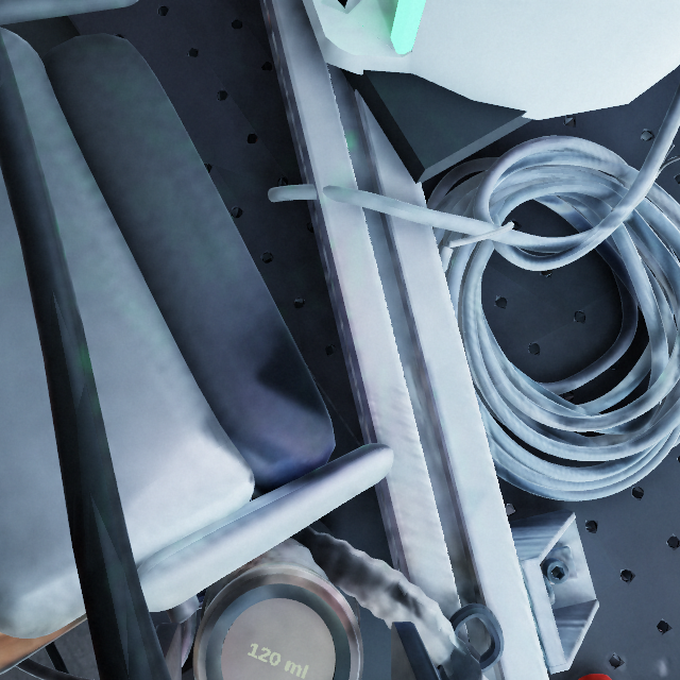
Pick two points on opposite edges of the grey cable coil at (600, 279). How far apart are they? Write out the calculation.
Physical size ~ 13.8 cm
Endpoints: (538, 138), (673, 446)
Size in pixels = sqrt((673 - 538)**2 + (446 - 138)**2) = 336 px
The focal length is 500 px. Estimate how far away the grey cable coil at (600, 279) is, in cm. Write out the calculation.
Depth = focal length * physical size / size in pixels = 500 * 13.8 / 336 = 20.5 cm
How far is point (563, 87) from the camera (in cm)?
17.0
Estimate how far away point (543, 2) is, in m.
0.142
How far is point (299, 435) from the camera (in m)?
0.158
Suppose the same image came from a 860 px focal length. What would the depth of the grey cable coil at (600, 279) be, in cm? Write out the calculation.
Depth = focal length * physical size / size in pixels = 860 * 13.8 / 336 = 35.3 cm
